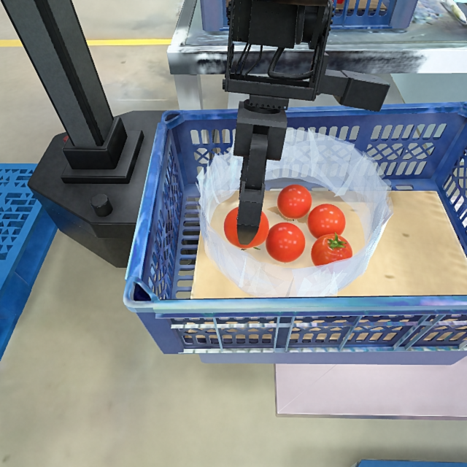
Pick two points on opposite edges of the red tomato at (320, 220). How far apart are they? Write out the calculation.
Real size ≈ 5.8 cm
Opposite edges: (307, 223), (345, 217)
Apparent size = sqrt((345 - 307)^2 + (223 - 217)^2) = 38 px
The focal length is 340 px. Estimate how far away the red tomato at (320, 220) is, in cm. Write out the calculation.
Depth = focal length * real size / apparent size = 340 * 5.8 / 38 = 51.9 cm
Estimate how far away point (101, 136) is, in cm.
104.9
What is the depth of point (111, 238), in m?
1.066
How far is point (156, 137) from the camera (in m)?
0.506
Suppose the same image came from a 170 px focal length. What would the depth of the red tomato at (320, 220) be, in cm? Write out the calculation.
Depth = focal length * real size / apparent size = 170 * 5.8 / 38 = 25.9 cm
